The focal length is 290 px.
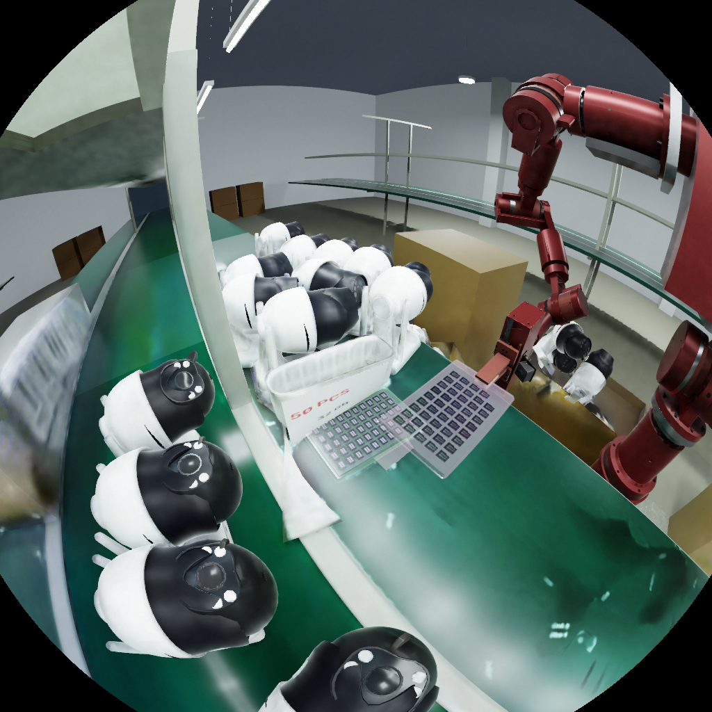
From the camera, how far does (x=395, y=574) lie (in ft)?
0.84

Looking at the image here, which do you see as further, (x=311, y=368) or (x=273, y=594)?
(x=311, y=368)

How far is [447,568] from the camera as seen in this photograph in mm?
258

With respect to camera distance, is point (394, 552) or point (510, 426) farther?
point (510, 426)

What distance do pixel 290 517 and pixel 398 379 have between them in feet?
0.99

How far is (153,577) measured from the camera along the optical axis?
12.0 cm

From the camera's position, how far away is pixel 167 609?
0.11 metres

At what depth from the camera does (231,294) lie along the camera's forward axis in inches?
17.60

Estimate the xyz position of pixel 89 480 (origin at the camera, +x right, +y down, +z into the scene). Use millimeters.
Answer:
(-448, 209, 302)

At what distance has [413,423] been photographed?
1.101 feet

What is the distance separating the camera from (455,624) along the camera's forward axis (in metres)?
0.20

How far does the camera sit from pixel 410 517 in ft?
1.03

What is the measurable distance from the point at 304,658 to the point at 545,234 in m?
0.83

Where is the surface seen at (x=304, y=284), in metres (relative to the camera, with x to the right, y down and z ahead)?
(-0.093, -0.131, 0.506)

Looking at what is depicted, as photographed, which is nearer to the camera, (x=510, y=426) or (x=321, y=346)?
(x=510, y=426)

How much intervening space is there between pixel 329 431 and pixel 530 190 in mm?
635

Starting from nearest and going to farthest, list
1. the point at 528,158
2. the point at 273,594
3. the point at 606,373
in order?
the point at 273,594
the point at 528,158
the point at 606,373

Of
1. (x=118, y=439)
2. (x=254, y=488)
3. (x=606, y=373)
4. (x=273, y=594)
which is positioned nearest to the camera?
(x=273, y=594)

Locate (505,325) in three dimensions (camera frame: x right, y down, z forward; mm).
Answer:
(225, -46, 393)

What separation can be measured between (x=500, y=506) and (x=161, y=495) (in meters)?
0.39

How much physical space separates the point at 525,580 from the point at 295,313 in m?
0.47

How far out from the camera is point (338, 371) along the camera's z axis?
0.50 meters

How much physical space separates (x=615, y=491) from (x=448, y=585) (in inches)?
12.79
